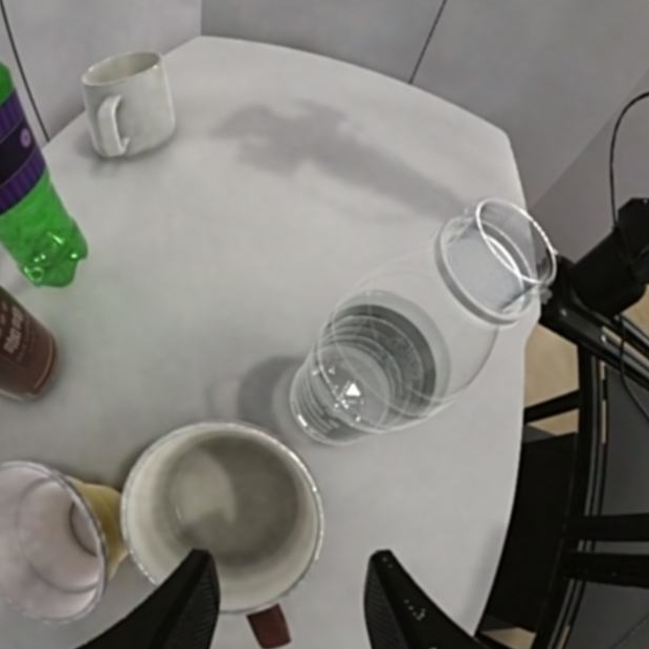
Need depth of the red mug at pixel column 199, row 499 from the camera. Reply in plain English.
Depth: 173 mm.

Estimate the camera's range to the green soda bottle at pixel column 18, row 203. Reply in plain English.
126 mm.

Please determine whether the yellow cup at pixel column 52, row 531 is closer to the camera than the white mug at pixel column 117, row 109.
Yep

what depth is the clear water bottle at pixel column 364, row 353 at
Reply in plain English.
About 100 mm from the camera.

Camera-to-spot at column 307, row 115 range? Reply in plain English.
I'd say 357 mm.

